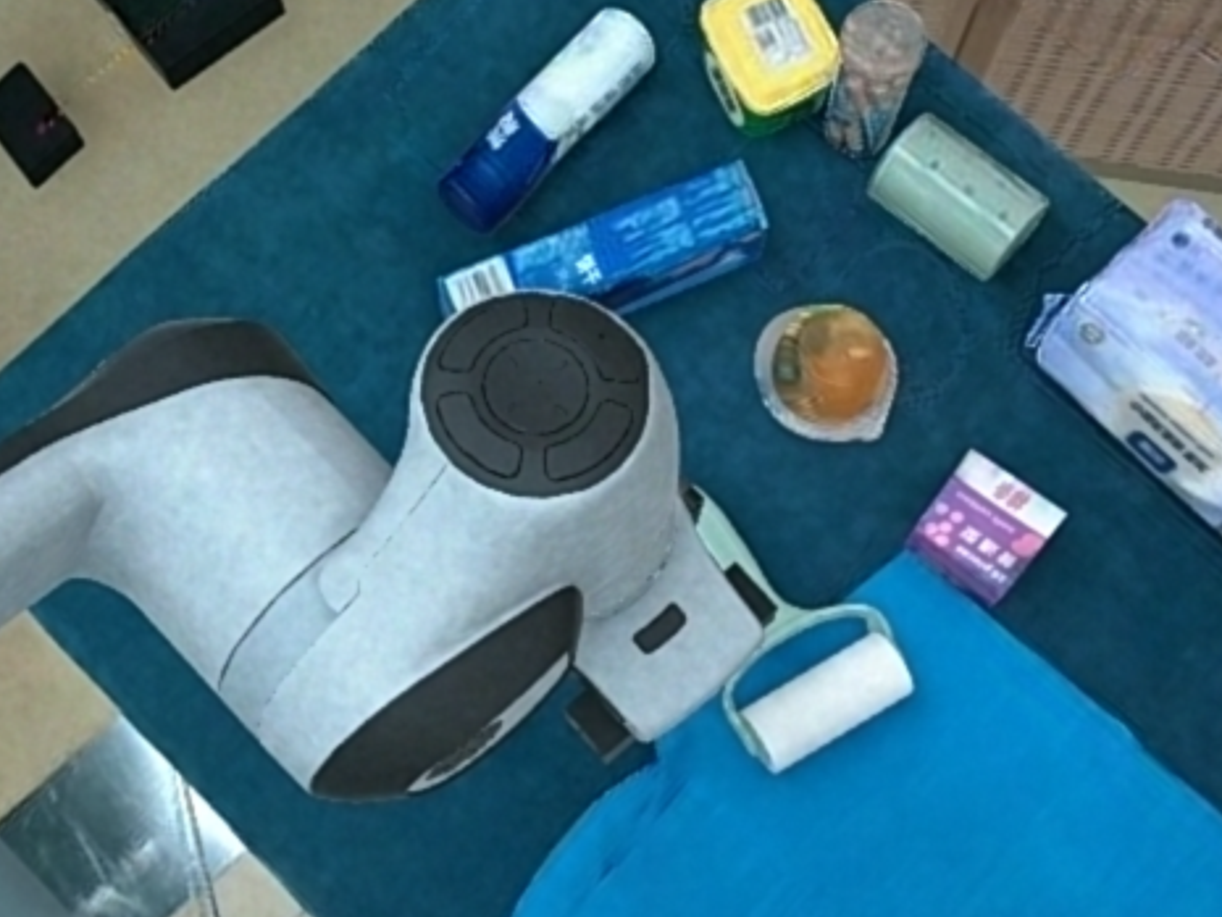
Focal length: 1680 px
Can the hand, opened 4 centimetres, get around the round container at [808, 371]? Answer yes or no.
No.
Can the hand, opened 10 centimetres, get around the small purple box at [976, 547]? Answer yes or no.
Yes.
